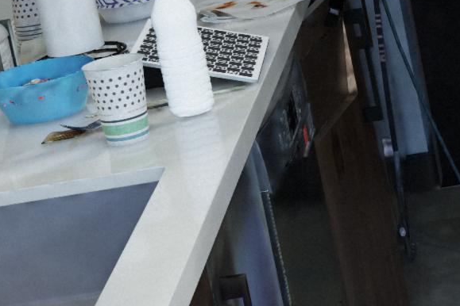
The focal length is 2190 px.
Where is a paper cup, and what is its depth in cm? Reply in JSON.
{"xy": [126, 107], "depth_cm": 302.5}
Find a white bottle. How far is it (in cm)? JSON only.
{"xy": [176, 69], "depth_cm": 310.6}
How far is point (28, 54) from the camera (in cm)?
373.6
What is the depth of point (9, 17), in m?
4.195
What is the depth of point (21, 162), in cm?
306.8
